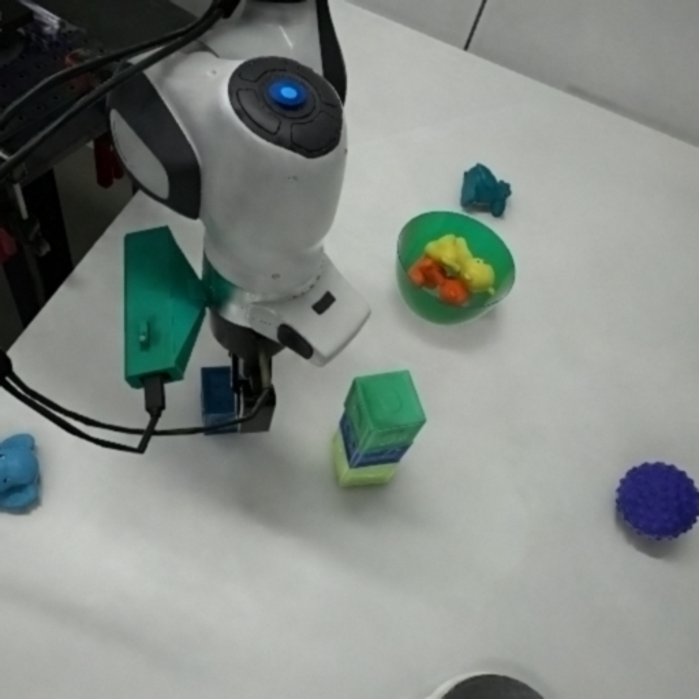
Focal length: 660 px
(1) Is the teal toy at column 492, row 194 further back in the scene than the yellow toy at column 444, row 247?
Solution: yes
(2) If you stretched a string from the yellow toy at column 444, row 247 straight to the purple ball at column 662, row 504, how long would it be?
Solution: 38.3 cm
(3) The green block at column 370, row 419 or the purple ball at column 662, row 504, which one's closer?
Solution: the green block
(4) Judging from the image, how far is the green block at column 370, row 419 from the teal toy at column 492, row 194?
Solution: 51.8 cm
(5) the depth at the spot at pixel column 208, row 242?
Solution: 46.0 cm
(6) Judging from the image, how far is the spot at pixel column 634, row 144 from the spot at pixel column 541, row 527?
Solution: 76.5 cm
(7) the camera and the spot at pixel column 610, row 381 less than 40 cm apart?
Solution: no
(8) What is the distance between the camera and the spot at pixel column 470, row 395?
Solution: 80.7 cm
